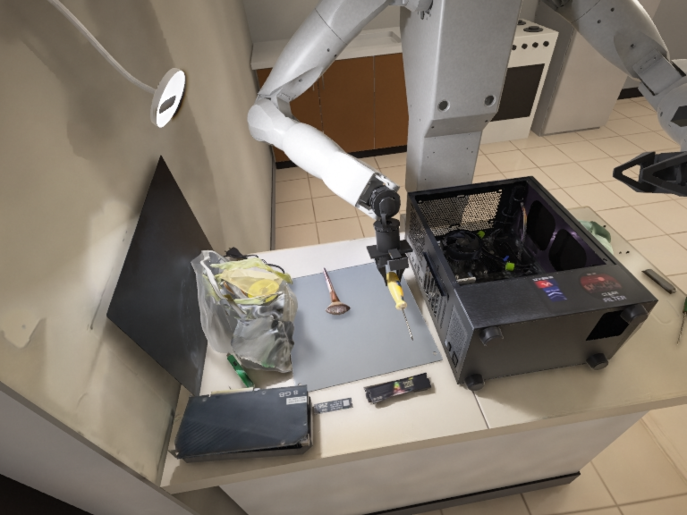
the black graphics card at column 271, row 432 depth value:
26.3 inches.
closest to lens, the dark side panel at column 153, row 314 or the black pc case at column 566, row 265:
The dark side panel.
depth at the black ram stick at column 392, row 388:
29.7 inches.
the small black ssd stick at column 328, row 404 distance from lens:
29.5 inches.
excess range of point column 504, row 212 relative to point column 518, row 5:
9.7 inches.
